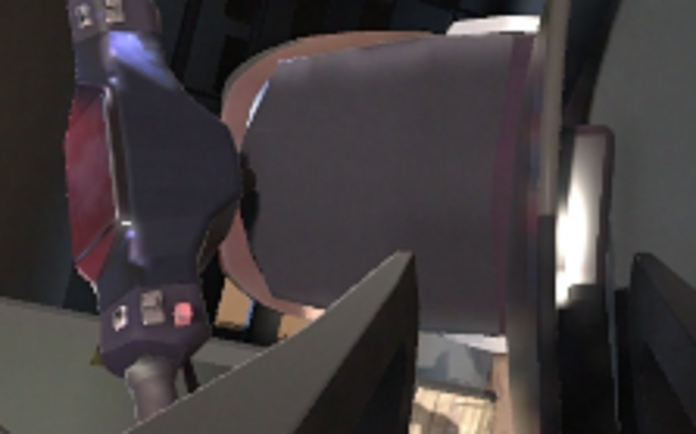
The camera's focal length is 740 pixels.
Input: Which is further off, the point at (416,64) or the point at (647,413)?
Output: point at (416,64)
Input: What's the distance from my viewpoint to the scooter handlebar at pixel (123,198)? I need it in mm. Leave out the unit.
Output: 758
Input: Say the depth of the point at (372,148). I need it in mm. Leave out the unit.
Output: 821
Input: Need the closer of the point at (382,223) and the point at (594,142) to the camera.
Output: point at (594,142)
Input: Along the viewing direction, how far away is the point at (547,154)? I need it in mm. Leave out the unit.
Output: 108
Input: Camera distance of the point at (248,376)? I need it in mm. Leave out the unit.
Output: 77
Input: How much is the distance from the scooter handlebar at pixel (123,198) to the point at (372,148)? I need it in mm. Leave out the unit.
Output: 247
